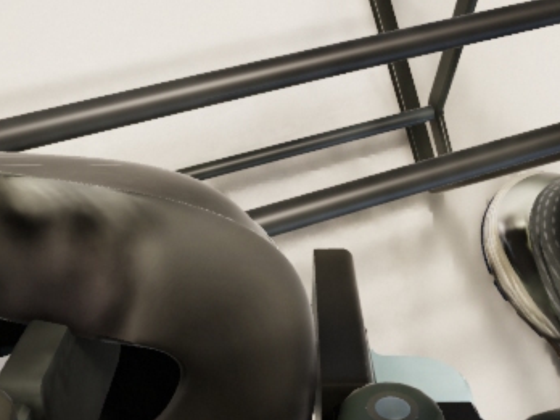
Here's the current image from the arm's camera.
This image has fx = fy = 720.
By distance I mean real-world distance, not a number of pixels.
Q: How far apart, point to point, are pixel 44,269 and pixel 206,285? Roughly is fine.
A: About 1 inch, straight-line.
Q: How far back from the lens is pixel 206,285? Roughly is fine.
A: I'd estimate 4 inches.
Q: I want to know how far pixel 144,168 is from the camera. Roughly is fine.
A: Maybe 5 inches.
